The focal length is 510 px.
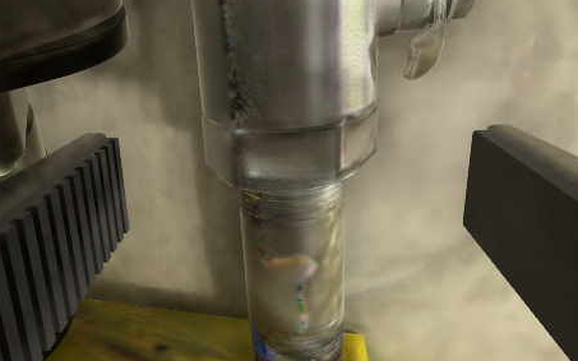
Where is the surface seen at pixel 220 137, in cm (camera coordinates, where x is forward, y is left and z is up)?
(12.3, 1.7, 1.0)

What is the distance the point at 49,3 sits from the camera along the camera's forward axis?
9.6cm

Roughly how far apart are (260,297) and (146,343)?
5.0cm

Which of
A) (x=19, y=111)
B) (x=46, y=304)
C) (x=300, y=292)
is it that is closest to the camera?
(x=46, y=304)

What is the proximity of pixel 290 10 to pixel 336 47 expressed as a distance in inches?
0.50

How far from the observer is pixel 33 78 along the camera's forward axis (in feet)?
0.326

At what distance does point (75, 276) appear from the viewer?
79 mm

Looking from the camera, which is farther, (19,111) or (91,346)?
(91,346)

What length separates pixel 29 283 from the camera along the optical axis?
6.5 cm

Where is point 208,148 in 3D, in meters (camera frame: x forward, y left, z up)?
(0.132, 0.021, 0.008)

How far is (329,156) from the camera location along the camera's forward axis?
116 mm

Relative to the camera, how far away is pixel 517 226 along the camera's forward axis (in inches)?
3.27

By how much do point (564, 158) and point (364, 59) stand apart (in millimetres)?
48

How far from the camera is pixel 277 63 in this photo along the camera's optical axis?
107 millimetres

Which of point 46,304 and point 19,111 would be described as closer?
point 46,304

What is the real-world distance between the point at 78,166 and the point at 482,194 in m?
0.072

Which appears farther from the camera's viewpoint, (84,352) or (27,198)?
(84,352)

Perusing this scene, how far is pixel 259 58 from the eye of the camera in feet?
0.350

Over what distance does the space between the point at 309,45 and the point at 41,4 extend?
0.053m

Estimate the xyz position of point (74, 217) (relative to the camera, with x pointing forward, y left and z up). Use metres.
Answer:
(0.078, 0.034, -0.006)

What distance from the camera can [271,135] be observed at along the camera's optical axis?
11.4cm

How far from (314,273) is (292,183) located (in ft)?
0.098

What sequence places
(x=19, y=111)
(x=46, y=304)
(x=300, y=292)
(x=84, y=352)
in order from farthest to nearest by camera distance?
(x=84, y=352) → (x=300, y=292) → (x=19, y=111) → (x=46, y=304)
